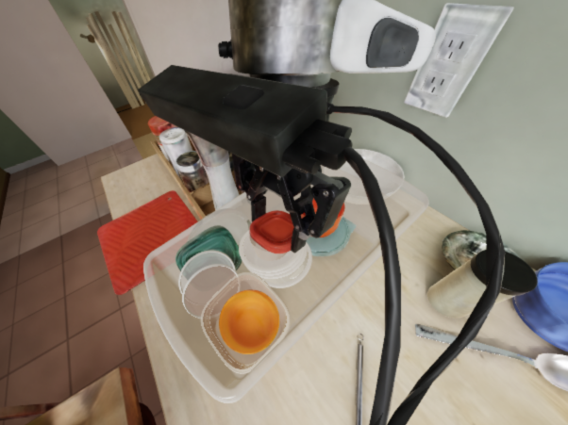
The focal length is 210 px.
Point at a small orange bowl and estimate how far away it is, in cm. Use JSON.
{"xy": [243, 318], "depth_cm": 30.6}
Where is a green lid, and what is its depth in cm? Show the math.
Pixel: (213, 234)
Endpoints: (180, 248), (238, 247)
Span in pixels = sqrt((238 - 180)**2 + (248 - 247)**2) = 58 px
Physical span ~ 8.5 cm
Depth = focal length * physical span / span in pixels = 210 * 8.5 / 58 = 30.8 cm
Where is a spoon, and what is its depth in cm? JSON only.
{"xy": [558, 371], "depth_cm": 24.3}
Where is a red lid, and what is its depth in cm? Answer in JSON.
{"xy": [278, 221], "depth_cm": 29.4}
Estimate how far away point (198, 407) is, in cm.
26.2
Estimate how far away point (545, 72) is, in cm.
22.7
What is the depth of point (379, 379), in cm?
6.2
